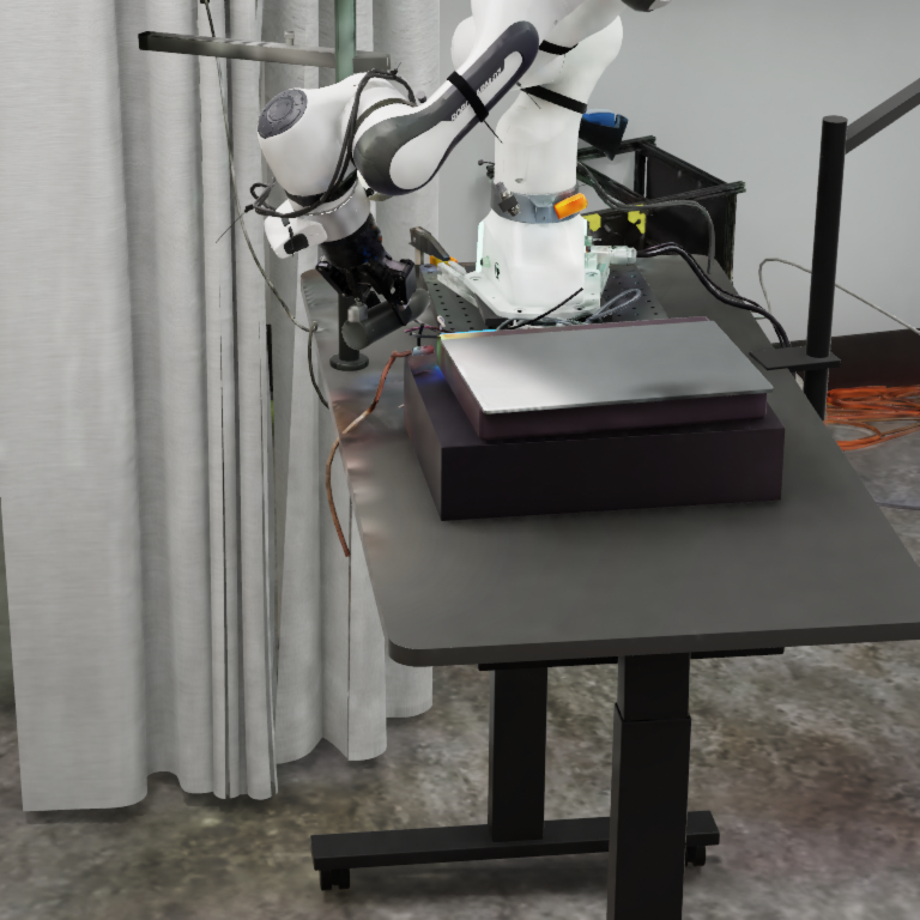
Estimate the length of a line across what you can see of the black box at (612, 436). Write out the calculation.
Real size ≈ 44.4 cm
Edges: (409, 436), (784, 436)
Size in the image = 784 - 409 = 375 px
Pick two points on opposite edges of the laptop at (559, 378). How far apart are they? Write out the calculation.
Real size ≈ 35.4 cm
Edges: (450, 387), (753, 364)
Size in the image = sqrt((753 - 450)^2 + (387 - 364)^2) = 304 px
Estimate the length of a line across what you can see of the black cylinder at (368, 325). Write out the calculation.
Real size ≈ 5.4 cm
Edges: (356, 303), (377, 340)
Size in the image = sqrt((377 - 356)^2 + (340 - 303)^2) = 43 px
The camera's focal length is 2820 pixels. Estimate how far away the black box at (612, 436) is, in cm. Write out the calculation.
Distance = focal length * real size / size in the image = 2820 * 44.4 / 375 = 333.9 cm
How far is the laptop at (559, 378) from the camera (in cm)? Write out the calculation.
Distance = focal length * real size / size in the image = 2820 * 35.4 / 304 = 328.4 cm
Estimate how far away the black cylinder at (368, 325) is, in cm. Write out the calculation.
Distance = focal length * real size / size in the image = 2820 * 5.4 / 43 = 354.1 cm
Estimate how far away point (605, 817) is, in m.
4.327
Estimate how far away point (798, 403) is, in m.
3.552
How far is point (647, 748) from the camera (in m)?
3.137
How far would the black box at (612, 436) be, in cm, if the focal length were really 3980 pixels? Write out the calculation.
Distance = focal length * real size / size in the image = 3980 * 44.4 / 375 = 471.2 cm
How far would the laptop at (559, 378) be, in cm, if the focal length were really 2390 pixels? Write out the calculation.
Distance = focal length * real size / size in the image = 2390 * 35.4 / 304 = 278.3 cm
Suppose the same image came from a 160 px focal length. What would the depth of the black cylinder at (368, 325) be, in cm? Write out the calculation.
Distance = focal length * real size / size in the image = 160 * 5.4 / 43 = 20.1 cm
